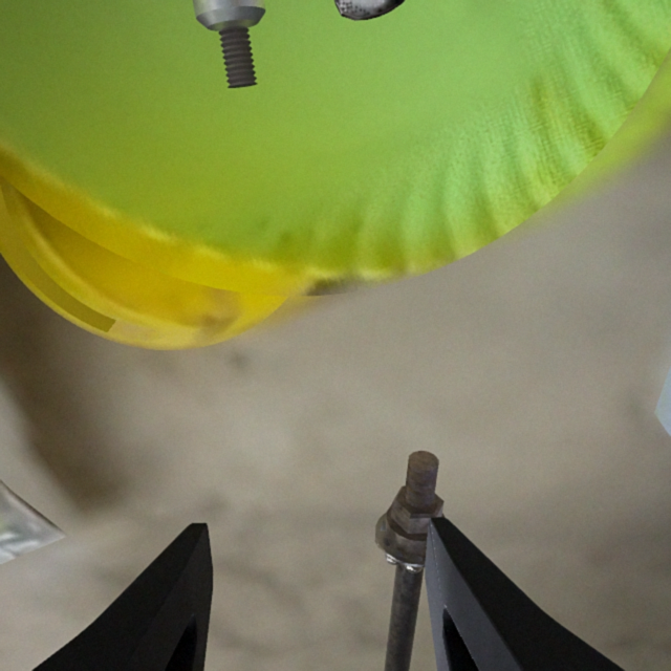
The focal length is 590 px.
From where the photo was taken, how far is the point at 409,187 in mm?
136

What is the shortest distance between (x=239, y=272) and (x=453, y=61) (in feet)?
0.228

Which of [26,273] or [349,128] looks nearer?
[349,128]

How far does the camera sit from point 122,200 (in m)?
0.130

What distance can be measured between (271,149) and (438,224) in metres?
0.042

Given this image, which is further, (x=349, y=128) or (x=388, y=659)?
(x=388, y=659)

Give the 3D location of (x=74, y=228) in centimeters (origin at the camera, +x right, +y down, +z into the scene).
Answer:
(-5.7, -2.4, 12.9)

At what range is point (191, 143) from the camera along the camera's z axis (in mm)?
131

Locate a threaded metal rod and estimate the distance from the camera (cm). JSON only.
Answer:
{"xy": [401, 523], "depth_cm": 18.2}

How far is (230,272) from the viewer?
0.135 metres

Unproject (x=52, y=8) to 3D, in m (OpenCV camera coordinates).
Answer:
(-0.058, -0.067, 0.121)

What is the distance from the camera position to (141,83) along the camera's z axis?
5.11 inches

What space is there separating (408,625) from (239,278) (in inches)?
5.50

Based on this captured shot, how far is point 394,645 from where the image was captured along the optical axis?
0.685 ft

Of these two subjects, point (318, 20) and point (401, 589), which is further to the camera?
point (401, 589)

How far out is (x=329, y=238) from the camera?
0.137 m

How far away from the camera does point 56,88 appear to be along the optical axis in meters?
0.124
